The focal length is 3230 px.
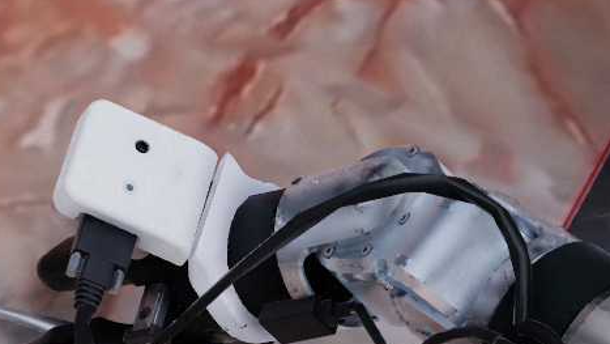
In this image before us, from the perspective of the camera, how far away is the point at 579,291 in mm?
1094

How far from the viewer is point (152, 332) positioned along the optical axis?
1.210m

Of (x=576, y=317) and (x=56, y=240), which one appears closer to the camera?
(x=576, y=317)

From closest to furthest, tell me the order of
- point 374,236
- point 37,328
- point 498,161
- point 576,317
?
point 576,317, point 374,236, point 37,328, point 498,161

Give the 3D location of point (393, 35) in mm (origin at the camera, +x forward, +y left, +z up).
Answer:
(1413, -39, 59)

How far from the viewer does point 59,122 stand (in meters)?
1.370

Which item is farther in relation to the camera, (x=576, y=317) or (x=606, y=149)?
(x=606, y=149)

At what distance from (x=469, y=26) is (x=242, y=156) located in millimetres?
124

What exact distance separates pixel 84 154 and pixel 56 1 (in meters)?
0.226

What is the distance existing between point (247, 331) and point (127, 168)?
0.259ft

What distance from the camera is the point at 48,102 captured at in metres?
1.374

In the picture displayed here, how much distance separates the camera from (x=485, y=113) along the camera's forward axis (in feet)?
4.583

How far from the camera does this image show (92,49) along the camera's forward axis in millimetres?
1391

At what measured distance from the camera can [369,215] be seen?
3.826ft

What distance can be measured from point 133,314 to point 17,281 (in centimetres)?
5.0

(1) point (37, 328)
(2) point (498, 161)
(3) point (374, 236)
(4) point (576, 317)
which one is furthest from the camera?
(2) point (498, 161)

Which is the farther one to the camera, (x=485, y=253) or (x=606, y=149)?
(x=606, y=149)

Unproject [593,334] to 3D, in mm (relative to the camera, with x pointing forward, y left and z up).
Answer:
(1080, -96, -54)

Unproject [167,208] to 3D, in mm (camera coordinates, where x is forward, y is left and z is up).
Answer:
(1192, 51, -13)

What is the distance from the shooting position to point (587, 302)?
3.575 ft

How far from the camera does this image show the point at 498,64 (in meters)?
1.411

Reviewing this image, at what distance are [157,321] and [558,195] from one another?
23.6 cm

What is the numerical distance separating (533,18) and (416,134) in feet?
0.275
